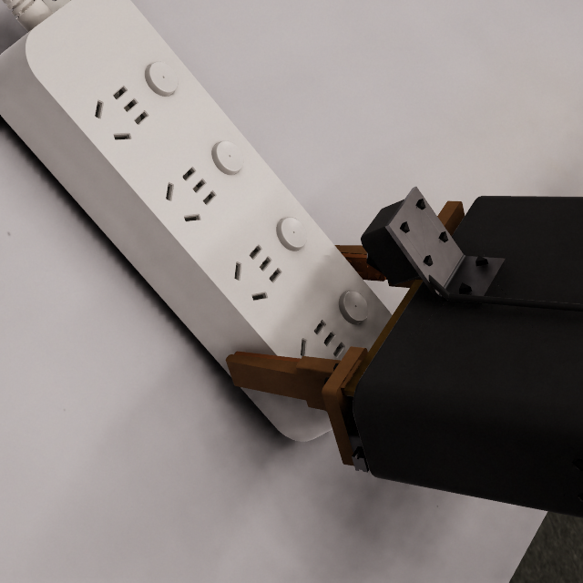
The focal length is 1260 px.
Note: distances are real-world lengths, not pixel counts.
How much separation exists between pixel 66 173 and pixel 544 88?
38.0cm

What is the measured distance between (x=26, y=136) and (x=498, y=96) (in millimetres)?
339

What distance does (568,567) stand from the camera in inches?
66.35

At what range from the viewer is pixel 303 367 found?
0.483 m

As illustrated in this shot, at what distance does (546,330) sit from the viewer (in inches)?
17.45

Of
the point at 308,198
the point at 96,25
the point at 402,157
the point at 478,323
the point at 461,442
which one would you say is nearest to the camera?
the point at 461,442

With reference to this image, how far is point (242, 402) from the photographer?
1.749 ft

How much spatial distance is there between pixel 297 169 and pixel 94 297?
14.5 centimetres

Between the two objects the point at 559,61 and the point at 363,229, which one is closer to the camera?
the point at 363,229

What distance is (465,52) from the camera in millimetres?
732

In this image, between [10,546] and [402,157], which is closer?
[10,546]

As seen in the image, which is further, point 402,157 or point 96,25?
point 402,157

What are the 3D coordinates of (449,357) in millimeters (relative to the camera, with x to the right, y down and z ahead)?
(56, 23, 445)

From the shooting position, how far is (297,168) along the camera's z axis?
60.4 centimetres

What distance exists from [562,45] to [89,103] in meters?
0.417

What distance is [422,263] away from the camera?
0.470m

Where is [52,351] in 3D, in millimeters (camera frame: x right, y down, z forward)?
(-91, 23, 480)

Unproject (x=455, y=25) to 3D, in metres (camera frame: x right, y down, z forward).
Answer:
(0.096, -0.156, 0.734)

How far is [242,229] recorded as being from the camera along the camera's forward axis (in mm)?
514

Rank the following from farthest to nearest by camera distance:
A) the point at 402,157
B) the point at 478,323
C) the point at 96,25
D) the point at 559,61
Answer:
the point at 559,61 → the point at 402,157 → the point at 96,25 → the point at 478,323

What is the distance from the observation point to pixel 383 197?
0.639m

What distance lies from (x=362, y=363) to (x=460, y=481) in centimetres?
5.7

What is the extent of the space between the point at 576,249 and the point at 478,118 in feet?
0.827
